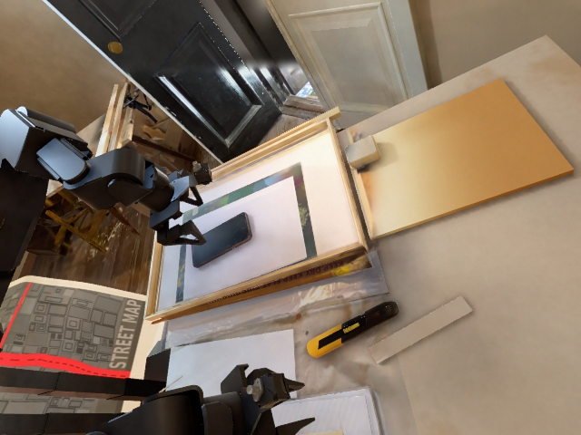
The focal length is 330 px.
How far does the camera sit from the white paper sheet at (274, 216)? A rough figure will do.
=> 0.67 m
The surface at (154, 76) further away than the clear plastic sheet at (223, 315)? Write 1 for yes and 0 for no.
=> 1
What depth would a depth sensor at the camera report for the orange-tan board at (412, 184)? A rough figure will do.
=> 0.56 m
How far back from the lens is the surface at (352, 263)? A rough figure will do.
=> 0.55 m
